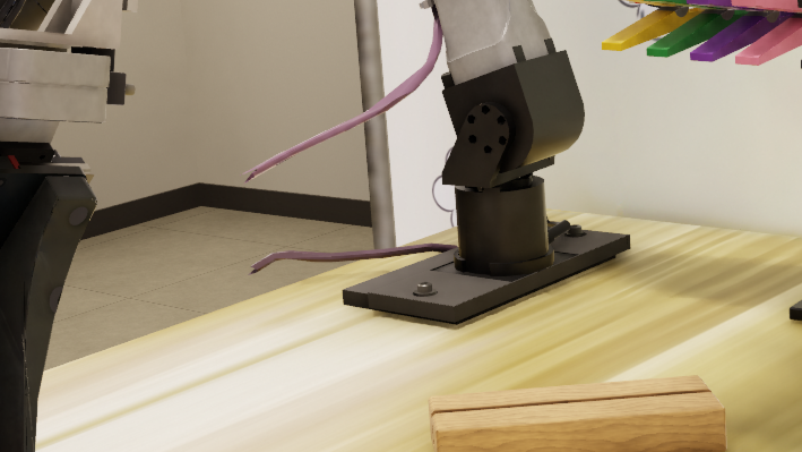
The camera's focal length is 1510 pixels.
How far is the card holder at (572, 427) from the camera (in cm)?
72.4
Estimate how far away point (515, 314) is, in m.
0.990
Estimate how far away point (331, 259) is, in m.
1.118
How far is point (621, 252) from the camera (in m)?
1.099
